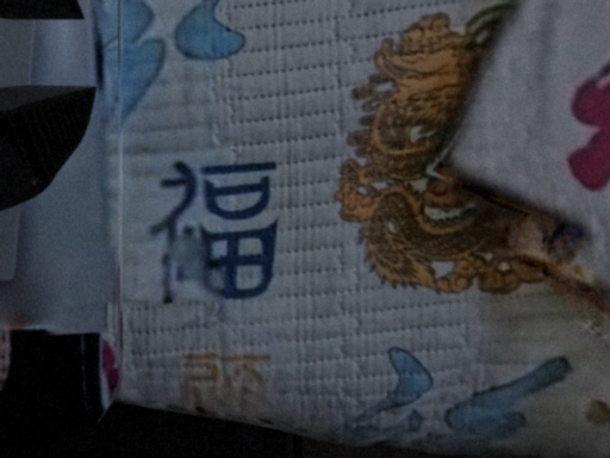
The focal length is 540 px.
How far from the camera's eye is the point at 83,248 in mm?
291

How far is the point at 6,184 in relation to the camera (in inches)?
5.10

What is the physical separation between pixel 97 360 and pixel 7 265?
6.9 cm

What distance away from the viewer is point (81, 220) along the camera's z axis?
0.291 metres

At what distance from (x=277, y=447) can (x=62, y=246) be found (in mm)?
319

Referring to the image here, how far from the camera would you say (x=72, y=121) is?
0.521 feet

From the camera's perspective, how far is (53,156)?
152mm

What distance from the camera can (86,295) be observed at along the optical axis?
0.292 metres

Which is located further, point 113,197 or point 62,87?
point 113,197

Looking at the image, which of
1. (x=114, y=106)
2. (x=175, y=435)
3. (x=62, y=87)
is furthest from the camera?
(x=175, y=435)

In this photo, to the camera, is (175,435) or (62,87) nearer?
(62,87)

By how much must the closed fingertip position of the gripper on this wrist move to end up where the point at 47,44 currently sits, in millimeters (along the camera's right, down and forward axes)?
(-57, -43, 120)

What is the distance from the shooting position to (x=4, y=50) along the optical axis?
0.282m

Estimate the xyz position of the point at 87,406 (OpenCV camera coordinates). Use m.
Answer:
(-0.119, 0.097, 0.295)

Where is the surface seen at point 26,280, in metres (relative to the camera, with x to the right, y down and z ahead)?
(-0.151, 0.028, 0.293)

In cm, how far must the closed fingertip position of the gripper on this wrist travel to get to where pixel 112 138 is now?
12.1

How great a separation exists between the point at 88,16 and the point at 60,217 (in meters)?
0.108

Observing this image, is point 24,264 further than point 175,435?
No

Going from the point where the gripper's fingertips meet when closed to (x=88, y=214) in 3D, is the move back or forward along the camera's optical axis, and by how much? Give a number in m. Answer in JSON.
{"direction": "forward", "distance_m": 0.120}

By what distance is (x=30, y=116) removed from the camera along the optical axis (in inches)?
5.49

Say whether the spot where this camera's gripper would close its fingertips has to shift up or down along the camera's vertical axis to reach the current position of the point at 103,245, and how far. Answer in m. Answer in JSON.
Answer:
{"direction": "down", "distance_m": 0.064}

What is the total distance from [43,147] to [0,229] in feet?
0.547

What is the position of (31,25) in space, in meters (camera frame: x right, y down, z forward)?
(-0.142, -0.105, 0.281)

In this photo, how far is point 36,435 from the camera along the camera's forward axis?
11.77 inches

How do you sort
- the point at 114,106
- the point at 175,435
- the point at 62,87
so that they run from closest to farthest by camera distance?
the point at 62,87 → the point at 114,106 → the point at 175,435

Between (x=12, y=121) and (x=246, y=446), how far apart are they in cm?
43.3

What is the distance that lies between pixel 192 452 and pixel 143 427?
5.2 centimetres
